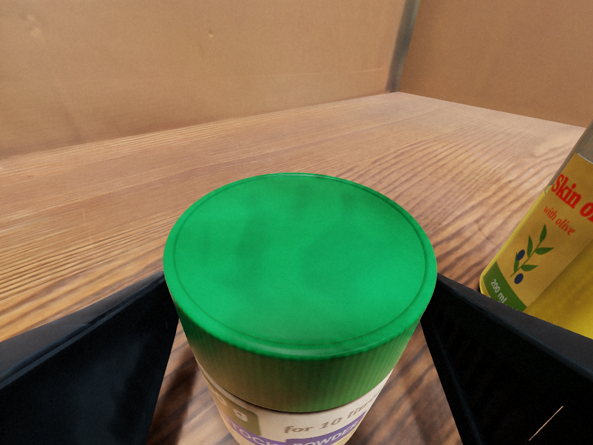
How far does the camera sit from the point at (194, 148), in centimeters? 33.0 cm
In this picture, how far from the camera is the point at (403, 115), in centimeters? 50.6 cm
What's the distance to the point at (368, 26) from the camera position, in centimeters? 53.3 cm
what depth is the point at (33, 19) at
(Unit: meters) 0.254 m
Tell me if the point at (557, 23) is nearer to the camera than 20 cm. no
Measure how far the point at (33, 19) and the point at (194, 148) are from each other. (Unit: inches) 7.2 in
